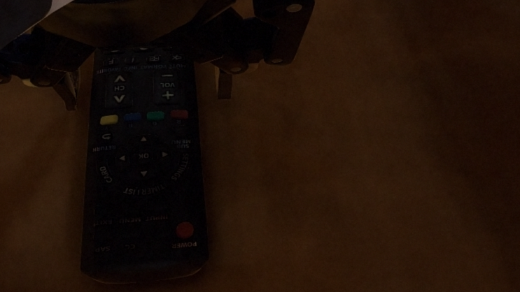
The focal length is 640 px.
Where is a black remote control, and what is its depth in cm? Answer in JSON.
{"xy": [161, 222], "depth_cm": 26.2}
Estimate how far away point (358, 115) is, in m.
0.339
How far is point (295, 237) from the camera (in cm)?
28.6
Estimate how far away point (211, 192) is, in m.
0.301
